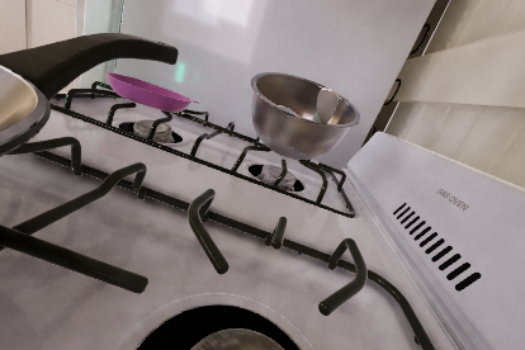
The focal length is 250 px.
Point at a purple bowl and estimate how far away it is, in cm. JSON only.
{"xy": [146, 98], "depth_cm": 34.0}
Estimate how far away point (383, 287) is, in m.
0.204
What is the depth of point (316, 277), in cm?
20.9
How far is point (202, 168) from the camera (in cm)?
29.6
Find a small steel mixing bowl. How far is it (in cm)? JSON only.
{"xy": [278, 136], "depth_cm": 34.8}
